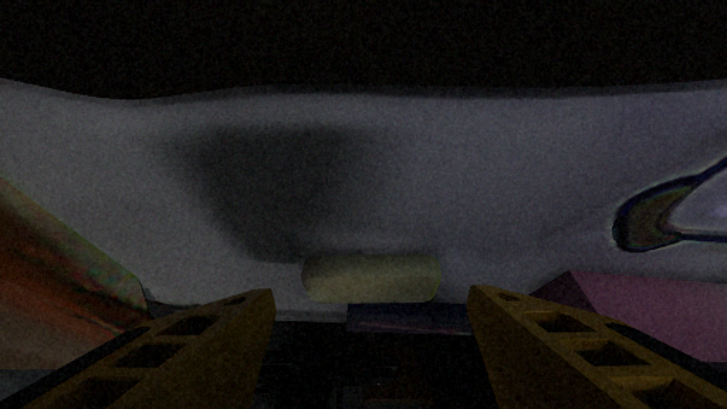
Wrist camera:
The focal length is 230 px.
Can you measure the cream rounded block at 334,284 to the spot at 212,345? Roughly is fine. About 5 cm.
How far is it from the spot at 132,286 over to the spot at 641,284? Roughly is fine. About 25 cm.
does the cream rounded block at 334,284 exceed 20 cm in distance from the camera no
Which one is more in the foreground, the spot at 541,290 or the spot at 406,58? The spot at 406,58 sits closer.
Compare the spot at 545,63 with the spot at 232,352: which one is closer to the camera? the spot at 545,63
